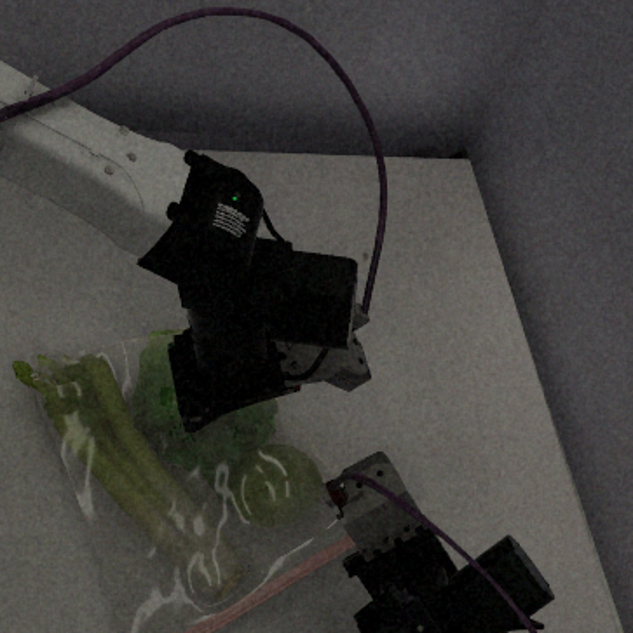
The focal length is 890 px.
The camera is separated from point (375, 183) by 1139 mm.
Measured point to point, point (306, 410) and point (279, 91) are 402 mm apart.
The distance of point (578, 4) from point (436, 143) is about 297 mm.
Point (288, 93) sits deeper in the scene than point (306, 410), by 154 mm.
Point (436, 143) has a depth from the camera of 1228 mm.
